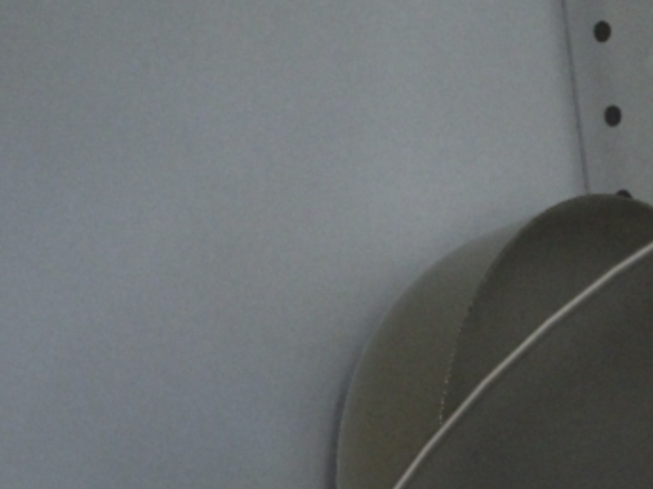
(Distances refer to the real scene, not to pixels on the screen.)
**What is the Euclidean distance between pixel (570,221) and pixel (446,410)?**
Just about 5.4 cm.

**how far is it pixel (638,212) to pixel (625,465)**
Just about 19.7 cm.

**From this vantage point, how far off is pixel (625,465)?**
I'd estimate 12.6 cm.

**Which one is more in the foreground, pixel (593,425) or pixel (402,429)?**
Pixel (593,425), by the look of it.

**is the camera less than 45 cm away from pixel (638,212)
(yes/no)**
Yes.

**Distance of pixel (593,425) relative to pixel (402,429)?**
15.0 cm or so.

**Which has the larger distance to the camera, pixel (572,472) or pixel (570,221)?**
Pixel (570,221), it's more distant.

**Report the depth value at pixel (446,410).**
Depth: 32.6 cm.

